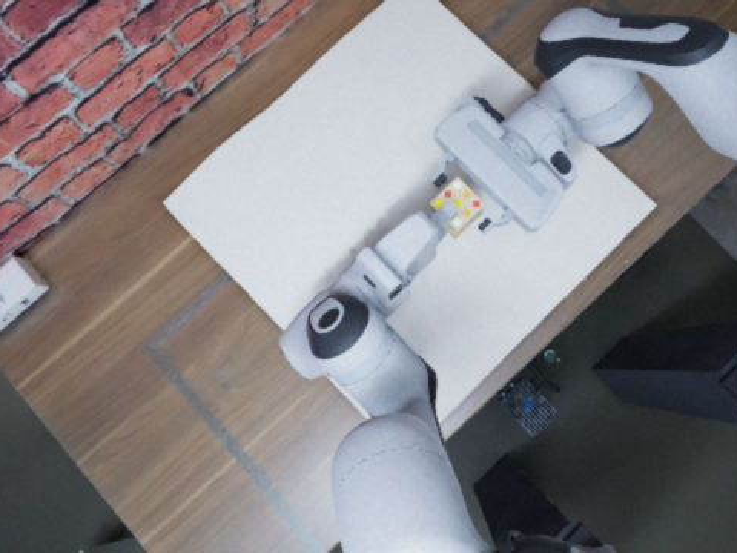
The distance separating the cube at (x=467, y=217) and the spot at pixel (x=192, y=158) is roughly 58 cm.
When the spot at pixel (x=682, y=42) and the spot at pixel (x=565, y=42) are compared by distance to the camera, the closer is the spot at pixel (x=682, y=42).
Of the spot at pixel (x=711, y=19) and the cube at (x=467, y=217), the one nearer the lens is the cube at (x=467, y=217).
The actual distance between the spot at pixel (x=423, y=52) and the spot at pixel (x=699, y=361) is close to 77 cm.
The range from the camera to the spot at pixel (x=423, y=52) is 117 cm.
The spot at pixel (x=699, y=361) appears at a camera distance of 118 cm.
